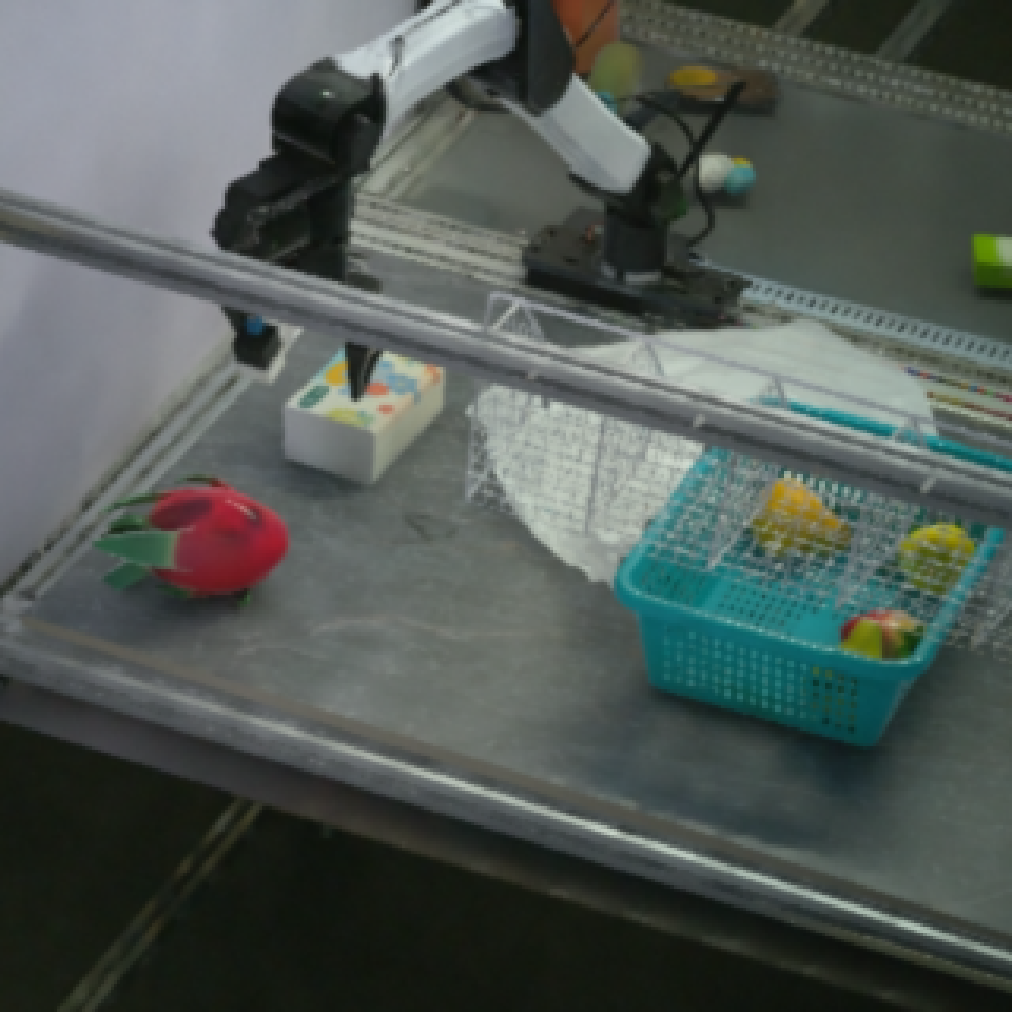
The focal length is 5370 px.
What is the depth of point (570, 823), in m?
4.25
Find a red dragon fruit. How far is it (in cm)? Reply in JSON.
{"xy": [207, 555], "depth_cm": 441.6}
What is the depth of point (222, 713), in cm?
435.0
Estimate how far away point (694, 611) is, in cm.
429.7
